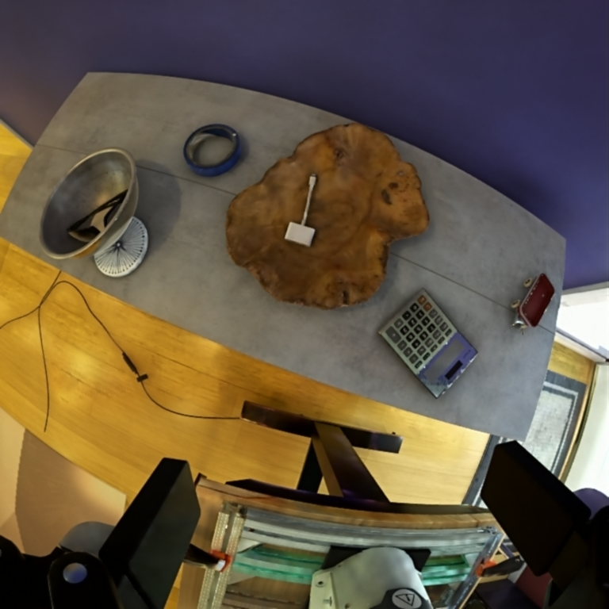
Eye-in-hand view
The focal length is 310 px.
Q1. Now determine: point (276,479) or the blue tape roll at (197,135), which is farther from the camera? Answer in a sentence.
A1. It's point (276,479).

Q2. Estimate the camera's range to the white adapter at (292,233). In mm, please. Tell me briefly.
A2. Somewhere near 430 mm.

Q3. Of point (285,441) and the red toy wagon at (533,312), which sits deeper in the scene? Tell me briefly.
A3. Point (285,441), by depth.

Q4. Tell me how far into the scene the calculator at (419,330) sits, measured from the camera. In mm, please. Answer in a sentence.
A4. I'd estimate 436 mm.

Q5. Checking: how far is point (79,465) from my camera right now in mm? Tell me briefly.
A5. Maybe 1063 mm.

Q6. In this picture, how far from the camera is the brown wooden slab at (379,202) in mm? Tell me briefly.
A6. Around 446 mm.

Q7. camera to point (169,252) distance pls
In mm, please. Tell me briefly.
A7. Looks like 437 mm.

